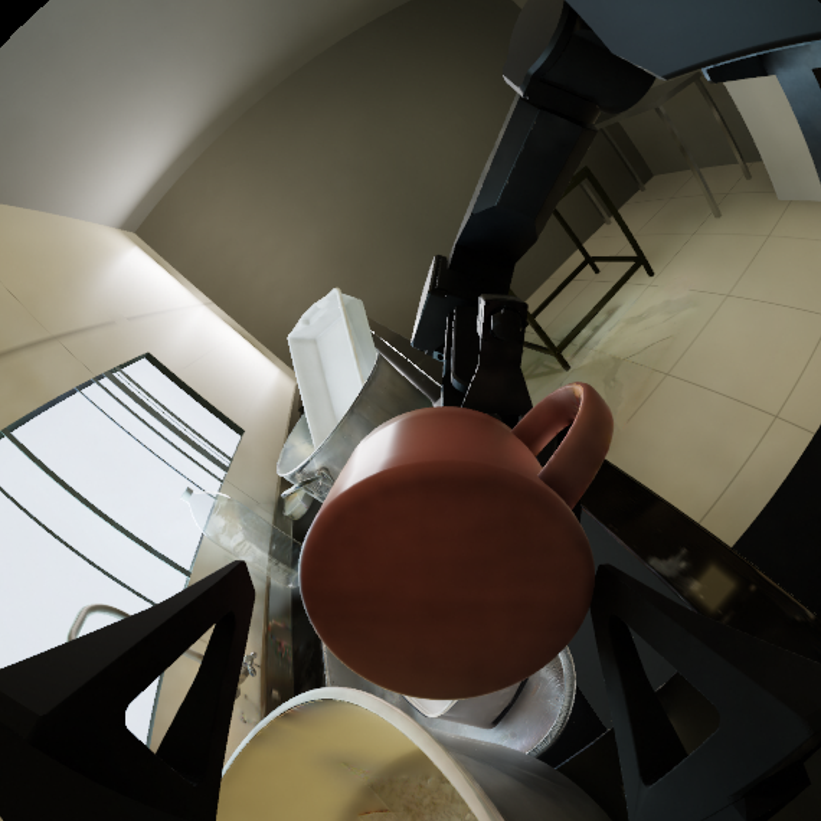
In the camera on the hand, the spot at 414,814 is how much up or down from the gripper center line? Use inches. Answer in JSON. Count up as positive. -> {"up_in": -15.2}
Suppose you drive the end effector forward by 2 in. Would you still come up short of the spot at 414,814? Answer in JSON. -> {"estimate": false}
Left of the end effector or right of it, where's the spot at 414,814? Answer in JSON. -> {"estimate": "left"}
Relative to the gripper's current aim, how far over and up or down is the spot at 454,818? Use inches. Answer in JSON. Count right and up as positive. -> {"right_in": 0.9, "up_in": -13.9}
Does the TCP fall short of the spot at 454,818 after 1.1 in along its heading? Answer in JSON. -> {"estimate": false}
